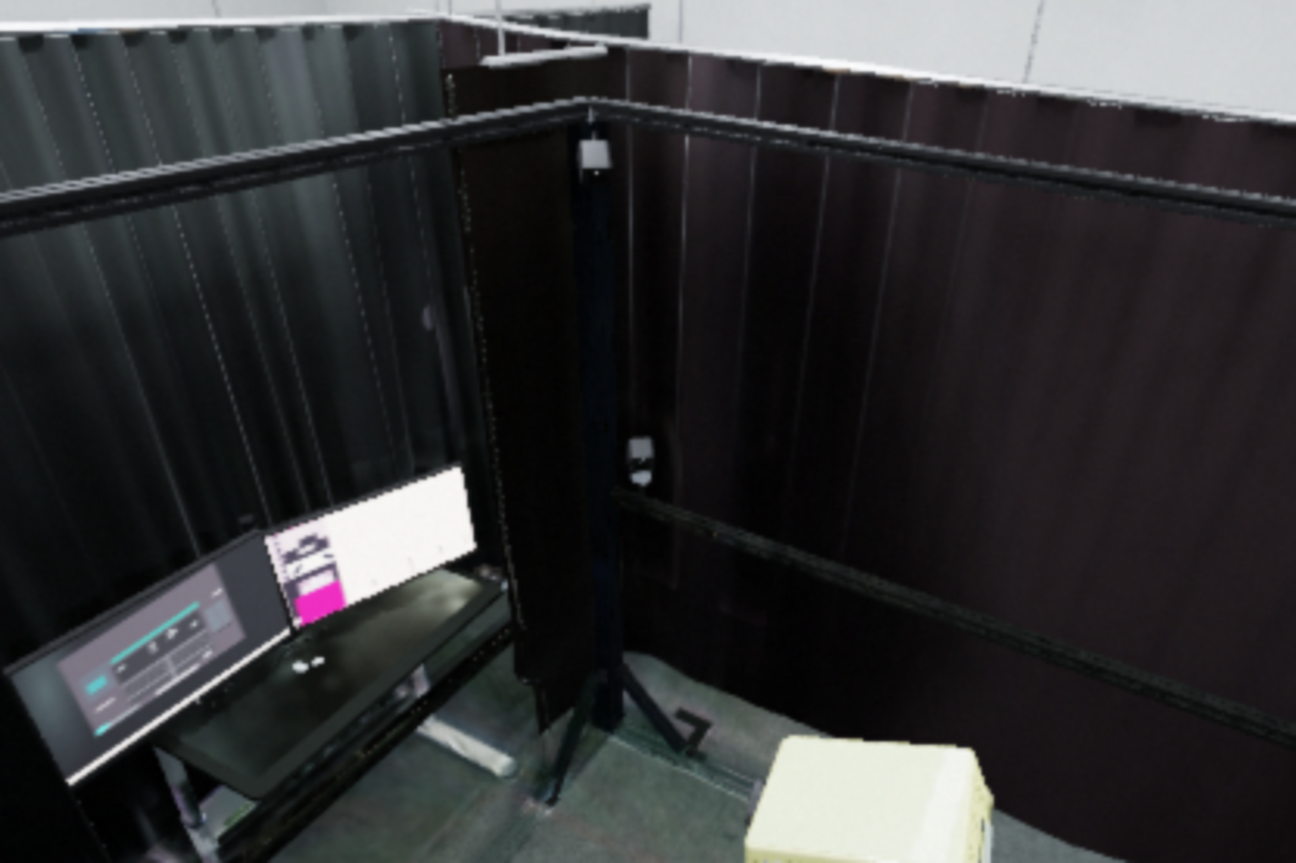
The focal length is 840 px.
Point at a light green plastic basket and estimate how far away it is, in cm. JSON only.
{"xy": [914, 814], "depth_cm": 101.2}
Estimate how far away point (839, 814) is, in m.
1.035
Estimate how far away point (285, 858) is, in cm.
241.1
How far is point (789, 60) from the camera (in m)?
1.918
